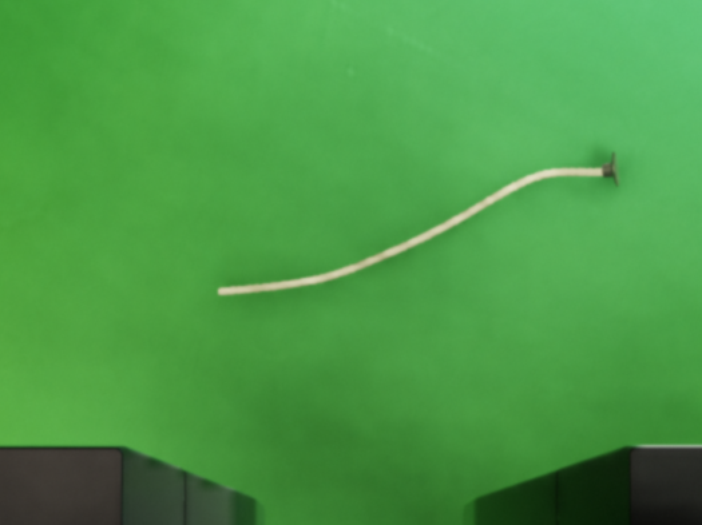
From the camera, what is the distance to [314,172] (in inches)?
9.82

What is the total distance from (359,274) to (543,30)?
0.090 meters

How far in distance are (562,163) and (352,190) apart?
6.2 centimetres

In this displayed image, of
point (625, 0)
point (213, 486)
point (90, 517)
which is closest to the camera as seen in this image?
point (90, 517)

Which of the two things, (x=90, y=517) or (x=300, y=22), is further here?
(x=300, y=22)

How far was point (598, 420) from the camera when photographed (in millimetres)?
242

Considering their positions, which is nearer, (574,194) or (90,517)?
(90,517)

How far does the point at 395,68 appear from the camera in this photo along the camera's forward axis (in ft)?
0.804

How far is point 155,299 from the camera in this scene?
257mm

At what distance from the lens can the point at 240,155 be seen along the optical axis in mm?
252

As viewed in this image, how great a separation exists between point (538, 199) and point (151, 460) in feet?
0.569

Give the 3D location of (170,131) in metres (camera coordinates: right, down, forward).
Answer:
(-0.056, -0.040, 0.254)

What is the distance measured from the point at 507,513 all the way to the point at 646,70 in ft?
0.524

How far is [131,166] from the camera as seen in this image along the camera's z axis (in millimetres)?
257

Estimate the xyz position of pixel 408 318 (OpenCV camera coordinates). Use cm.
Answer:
(1.7, 1.7, 24.8)

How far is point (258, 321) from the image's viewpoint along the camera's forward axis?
0.832ft

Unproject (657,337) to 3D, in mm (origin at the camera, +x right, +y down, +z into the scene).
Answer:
(88, 22, 239)

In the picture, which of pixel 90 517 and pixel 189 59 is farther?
pixel 189 59

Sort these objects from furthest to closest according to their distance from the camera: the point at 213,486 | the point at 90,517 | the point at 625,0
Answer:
the point at 625,0, the point at 213,486, the point at 90,517

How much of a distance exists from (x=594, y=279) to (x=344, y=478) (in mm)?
95

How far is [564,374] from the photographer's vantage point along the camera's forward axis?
0.243m

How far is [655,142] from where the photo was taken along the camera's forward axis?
0.237m
